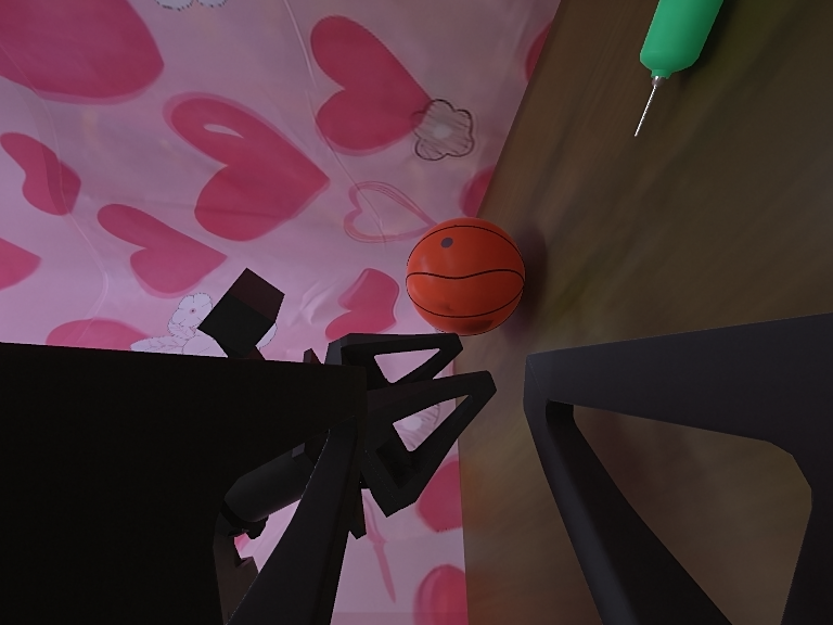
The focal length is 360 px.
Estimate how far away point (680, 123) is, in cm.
20.3
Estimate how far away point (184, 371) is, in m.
0.023
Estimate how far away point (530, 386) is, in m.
0.083
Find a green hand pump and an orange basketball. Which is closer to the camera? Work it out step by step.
Green hand pump: at (690, 32), depth ≈ 18.1 cm
Orange basketball: at (483, 287), depth ≈ 33.1 cm
Compare the depths: 18.1 < 33.1
Answer: green hand pump
